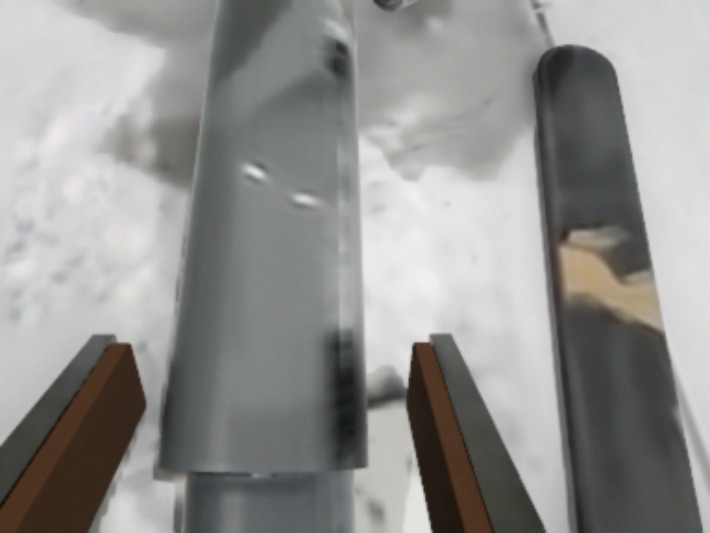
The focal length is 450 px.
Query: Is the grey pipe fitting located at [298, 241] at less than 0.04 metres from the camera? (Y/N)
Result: N
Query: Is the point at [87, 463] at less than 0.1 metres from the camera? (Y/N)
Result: Y
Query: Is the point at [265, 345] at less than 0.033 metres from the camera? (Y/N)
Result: N
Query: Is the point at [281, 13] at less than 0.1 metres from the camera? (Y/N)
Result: Y
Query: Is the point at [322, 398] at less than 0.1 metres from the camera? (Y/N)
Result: Y
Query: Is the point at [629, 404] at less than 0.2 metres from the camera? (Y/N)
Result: Y
